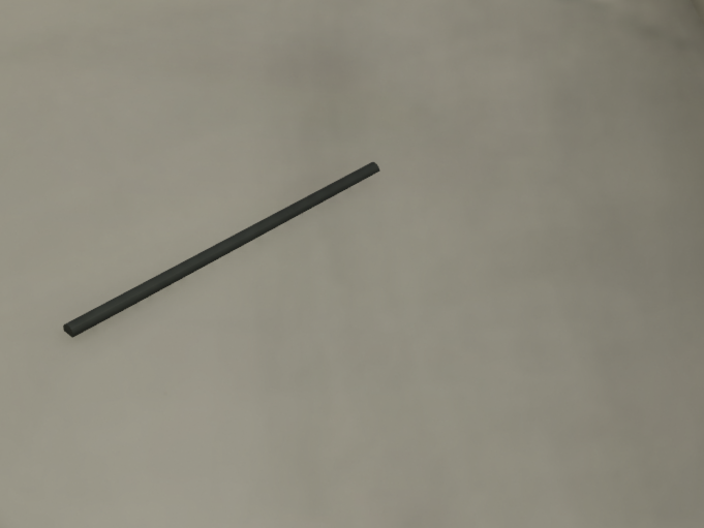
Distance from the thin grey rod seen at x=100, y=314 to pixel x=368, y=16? 8.2 cm
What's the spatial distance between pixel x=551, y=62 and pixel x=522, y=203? 3.5 cm
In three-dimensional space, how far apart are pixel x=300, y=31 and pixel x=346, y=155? 3.2 cm
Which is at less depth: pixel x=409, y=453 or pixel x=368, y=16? pixel x=409, y=453
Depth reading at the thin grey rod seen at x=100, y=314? 45.2 cm
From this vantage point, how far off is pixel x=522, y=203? 47.3 cm
